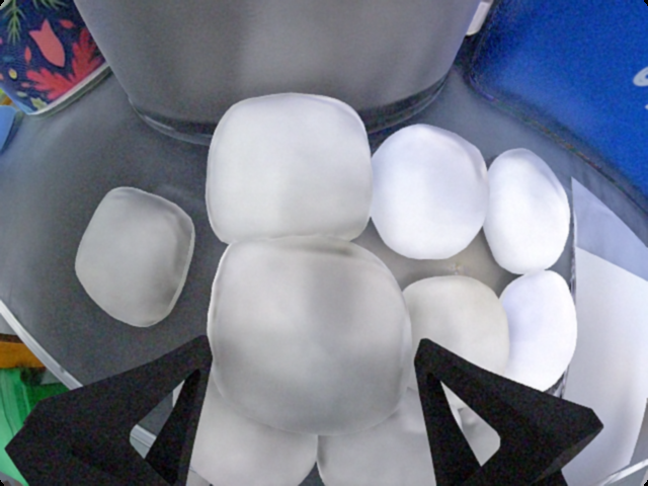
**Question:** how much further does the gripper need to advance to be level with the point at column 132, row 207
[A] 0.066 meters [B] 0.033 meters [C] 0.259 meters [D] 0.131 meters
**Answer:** A

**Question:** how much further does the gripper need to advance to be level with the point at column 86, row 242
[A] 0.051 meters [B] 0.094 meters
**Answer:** A

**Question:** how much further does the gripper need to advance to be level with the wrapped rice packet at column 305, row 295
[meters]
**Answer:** 0.014 meters

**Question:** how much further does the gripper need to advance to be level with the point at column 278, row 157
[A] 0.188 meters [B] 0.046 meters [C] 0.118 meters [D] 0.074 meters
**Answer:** B

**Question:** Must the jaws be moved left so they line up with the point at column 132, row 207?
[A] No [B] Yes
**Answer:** B

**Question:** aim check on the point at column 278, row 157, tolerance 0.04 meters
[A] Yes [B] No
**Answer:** B

